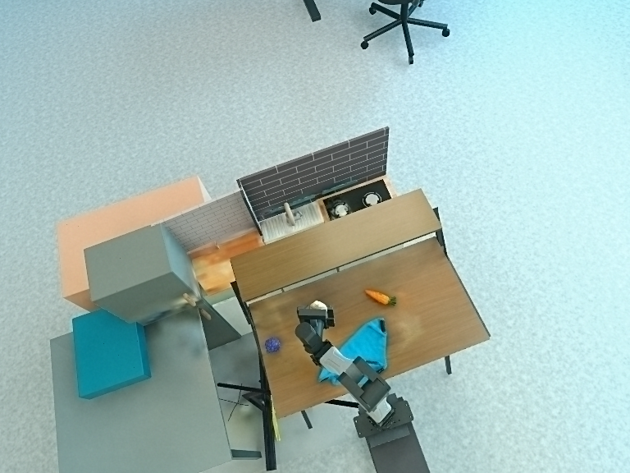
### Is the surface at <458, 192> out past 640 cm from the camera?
No.

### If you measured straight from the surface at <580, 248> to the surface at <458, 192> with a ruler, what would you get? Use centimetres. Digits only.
72

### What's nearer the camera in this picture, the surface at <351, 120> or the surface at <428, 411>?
surface at <428, 411>

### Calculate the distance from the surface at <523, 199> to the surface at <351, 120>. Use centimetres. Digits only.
120

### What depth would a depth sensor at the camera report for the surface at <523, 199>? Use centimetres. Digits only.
271

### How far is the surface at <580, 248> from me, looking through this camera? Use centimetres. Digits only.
255

